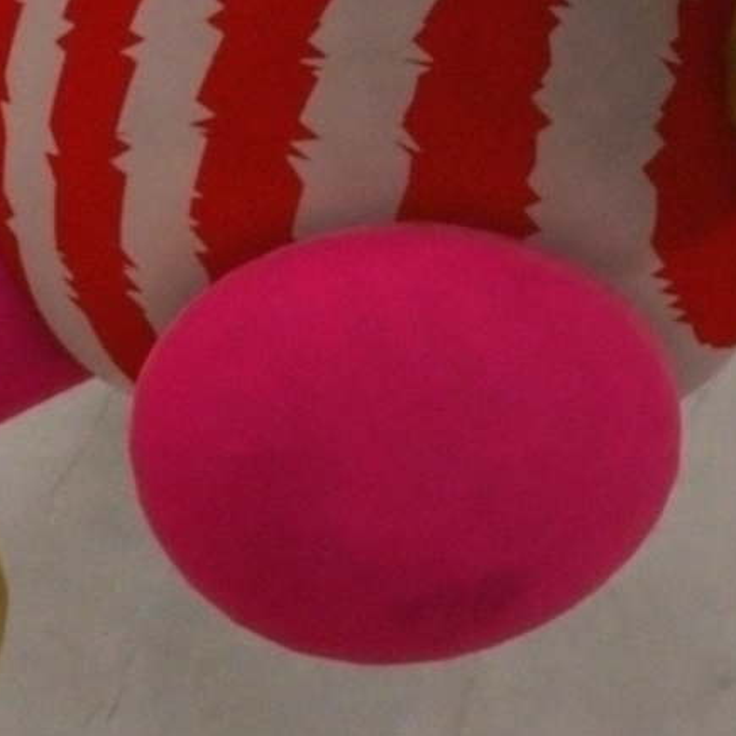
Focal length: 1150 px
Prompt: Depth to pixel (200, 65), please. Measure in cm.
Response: 10.2 centimetres

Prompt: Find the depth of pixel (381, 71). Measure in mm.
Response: 101 millimetres

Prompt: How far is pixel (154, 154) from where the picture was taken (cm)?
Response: 10.5 centimetres

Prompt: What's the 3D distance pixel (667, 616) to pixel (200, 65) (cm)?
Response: 20.0 centimetres

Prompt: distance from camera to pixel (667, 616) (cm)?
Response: 26.3 centimetres

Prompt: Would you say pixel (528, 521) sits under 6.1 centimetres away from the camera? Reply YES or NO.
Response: NO

